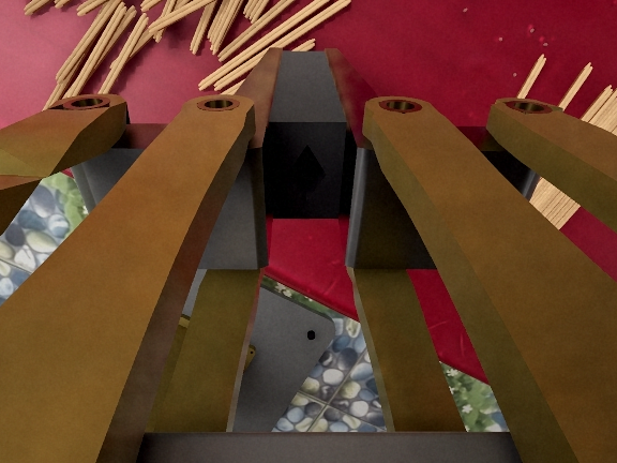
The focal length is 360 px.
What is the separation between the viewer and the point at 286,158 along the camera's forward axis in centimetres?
6.5

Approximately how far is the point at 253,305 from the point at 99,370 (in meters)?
0.04

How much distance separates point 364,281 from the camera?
0.06 meters

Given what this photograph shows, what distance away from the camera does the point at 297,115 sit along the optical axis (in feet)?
0.21

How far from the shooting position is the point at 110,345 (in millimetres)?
18

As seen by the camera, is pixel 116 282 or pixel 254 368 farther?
pixel 254 368

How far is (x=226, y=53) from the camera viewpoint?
0.435 feet

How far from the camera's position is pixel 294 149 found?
6.4 cm

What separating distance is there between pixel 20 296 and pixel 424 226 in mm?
29

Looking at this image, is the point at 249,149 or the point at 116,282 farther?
the point at 249,149

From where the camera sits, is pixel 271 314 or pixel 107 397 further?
pixel 271 314

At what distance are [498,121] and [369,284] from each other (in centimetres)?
3.1

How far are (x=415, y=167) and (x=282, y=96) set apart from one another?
0.05 m

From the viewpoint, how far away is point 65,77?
133 mm

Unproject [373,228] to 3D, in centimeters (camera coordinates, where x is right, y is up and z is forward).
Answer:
(1.0, 0.0, 5.8)

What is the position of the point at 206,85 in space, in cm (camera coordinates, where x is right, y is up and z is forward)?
(-3.9, 5.5, 13.6)

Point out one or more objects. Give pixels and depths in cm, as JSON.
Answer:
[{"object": "light-tan wooden stick", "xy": [75, 92], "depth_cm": 13.4}]

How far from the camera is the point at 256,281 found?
61 mm
